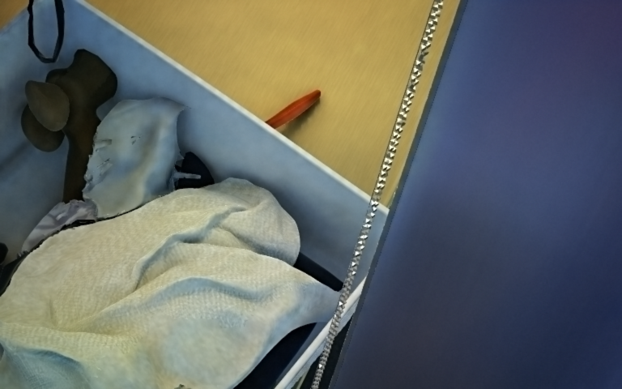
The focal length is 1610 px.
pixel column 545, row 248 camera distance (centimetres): 79
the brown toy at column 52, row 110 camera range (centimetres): 139
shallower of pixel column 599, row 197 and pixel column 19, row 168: pixel column 599, row 197
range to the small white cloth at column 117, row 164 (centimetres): 140
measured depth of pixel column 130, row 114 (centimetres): 140
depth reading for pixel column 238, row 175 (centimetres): 141
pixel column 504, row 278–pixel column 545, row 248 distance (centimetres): 4
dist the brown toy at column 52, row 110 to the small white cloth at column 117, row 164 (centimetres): 7
